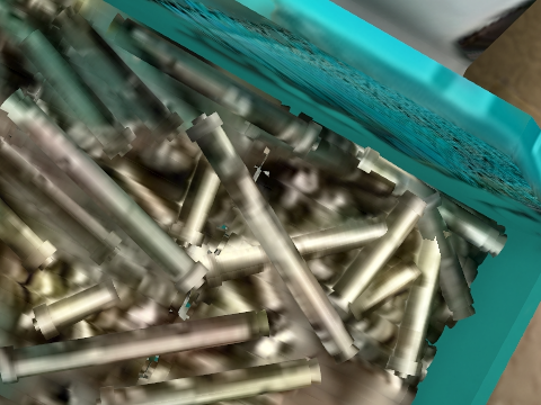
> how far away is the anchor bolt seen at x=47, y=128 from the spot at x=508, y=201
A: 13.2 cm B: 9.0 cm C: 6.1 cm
A
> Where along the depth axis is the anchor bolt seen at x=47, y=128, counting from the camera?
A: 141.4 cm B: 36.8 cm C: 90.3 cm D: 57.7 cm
B
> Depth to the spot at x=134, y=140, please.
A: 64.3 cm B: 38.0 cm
B
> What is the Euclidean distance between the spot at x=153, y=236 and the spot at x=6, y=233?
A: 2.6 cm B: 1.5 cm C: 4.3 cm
C
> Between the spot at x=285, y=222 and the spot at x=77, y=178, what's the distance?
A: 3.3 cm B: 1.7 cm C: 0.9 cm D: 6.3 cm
D
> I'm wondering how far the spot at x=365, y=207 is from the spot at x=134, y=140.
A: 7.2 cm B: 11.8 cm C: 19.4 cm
A
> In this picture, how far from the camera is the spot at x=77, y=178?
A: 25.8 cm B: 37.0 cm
B
